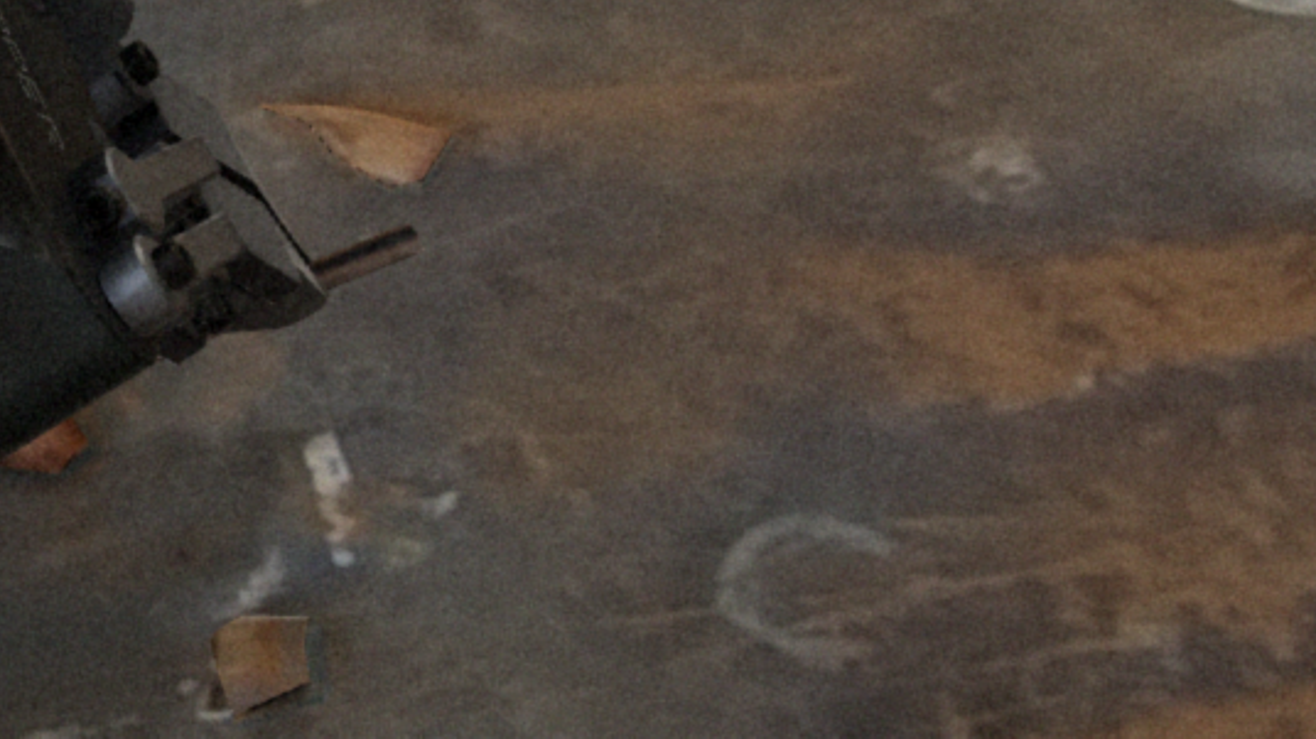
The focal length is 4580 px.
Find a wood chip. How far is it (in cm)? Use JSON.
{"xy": [254, 666], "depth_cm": 62.7}
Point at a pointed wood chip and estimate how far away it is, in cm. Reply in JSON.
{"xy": [396, 163], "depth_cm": 70.2}
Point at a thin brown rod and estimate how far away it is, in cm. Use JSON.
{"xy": [384, 256], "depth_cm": 62.5}
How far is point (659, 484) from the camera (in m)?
0.66
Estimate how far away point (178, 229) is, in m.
0.55
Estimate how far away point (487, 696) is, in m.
0.63
